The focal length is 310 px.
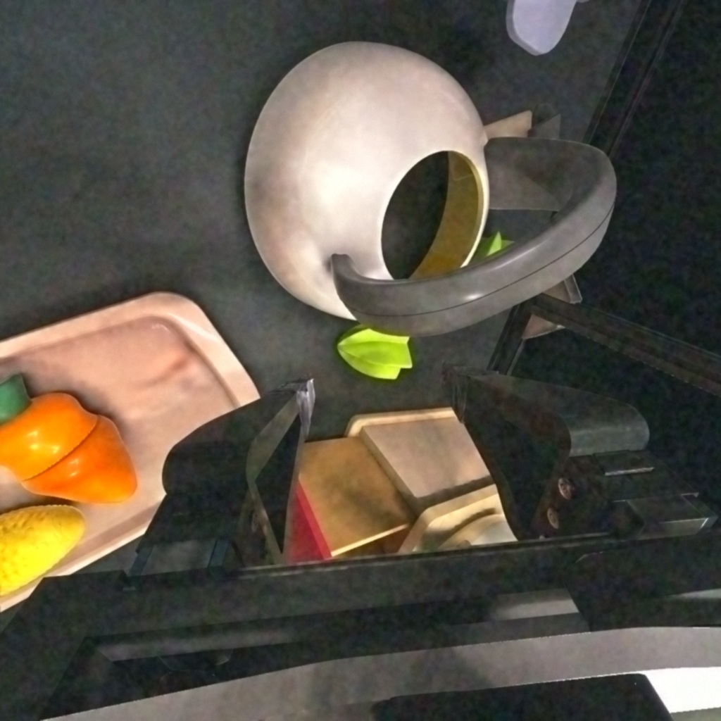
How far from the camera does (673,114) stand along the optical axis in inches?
8.53

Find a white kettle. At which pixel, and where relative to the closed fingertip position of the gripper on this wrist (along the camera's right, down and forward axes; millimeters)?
[343, 184], offset (-13, -69, -42)

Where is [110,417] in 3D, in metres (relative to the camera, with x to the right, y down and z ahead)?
(-0.136, 0.031, 0.168)

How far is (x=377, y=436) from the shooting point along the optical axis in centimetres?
26.7

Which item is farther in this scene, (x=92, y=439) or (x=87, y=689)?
(x=92, y=439)

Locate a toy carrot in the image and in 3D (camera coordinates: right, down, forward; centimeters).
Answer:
[21, 417], at (-13.7, 2.3, 12.5)

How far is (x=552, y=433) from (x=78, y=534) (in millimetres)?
230

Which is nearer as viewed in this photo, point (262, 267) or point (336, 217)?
point (336, 217)

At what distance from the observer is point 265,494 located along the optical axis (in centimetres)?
10.5

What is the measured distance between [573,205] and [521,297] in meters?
0.028

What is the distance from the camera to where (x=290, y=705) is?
0.030m

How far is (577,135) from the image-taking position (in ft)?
0.777

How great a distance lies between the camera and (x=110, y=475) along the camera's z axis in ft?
0.484

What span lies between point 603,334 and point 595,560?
0.900ft

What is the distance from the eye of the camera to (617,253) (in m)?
0.256

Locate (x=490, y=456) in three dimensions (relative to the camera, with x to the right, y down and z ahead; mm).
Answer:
(47, 35, 112)

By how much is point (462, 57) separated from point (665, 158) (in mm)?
177

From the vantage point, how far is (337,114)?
0.346 ft

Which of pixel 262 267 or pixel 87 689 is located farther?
pixel 262 267
